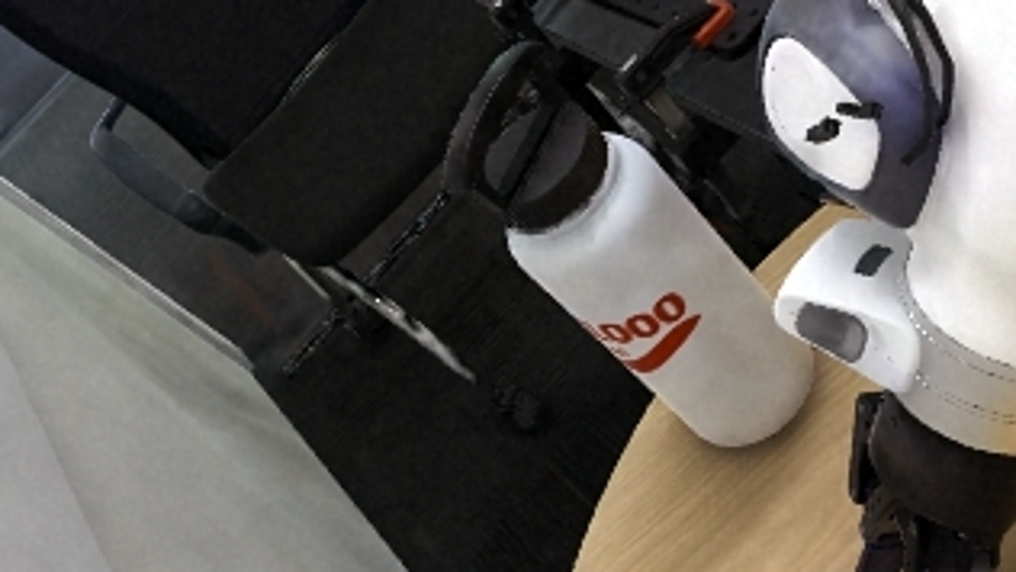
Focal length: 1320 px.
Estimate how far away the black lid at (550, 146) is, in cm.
65.1
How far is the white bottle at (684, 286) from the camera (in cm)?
72.9
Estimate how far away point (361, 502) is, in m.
2.013
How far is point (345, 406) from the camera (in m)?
2.175
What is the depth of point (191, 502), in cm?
127.2
